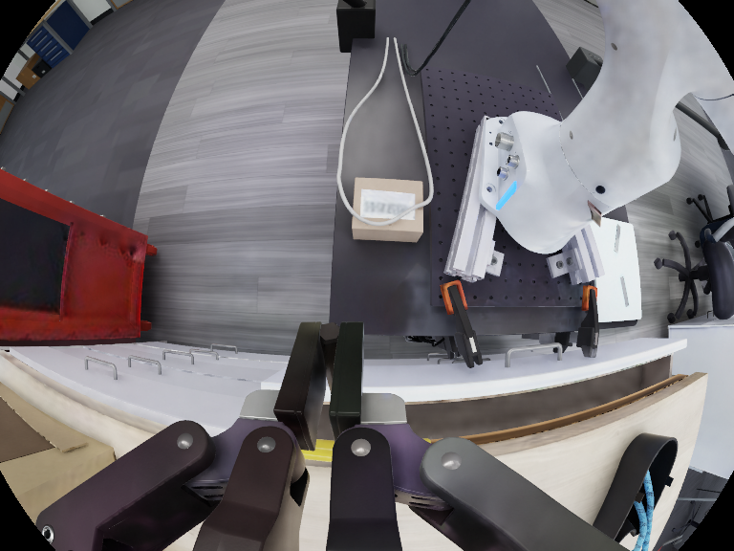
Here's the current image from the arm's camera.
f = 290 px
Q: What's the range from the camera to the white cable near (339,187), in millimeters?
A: 360 mm
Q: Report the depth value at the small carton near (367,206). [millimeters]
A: 360 mm
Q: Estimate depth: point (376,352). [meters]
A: 1.085 m
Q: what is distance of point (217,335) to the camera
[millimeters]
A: 1089 mm
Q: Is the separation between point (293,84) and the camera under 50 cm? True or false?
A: false
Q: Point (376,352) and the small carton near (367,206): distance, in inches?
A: 32.4 in
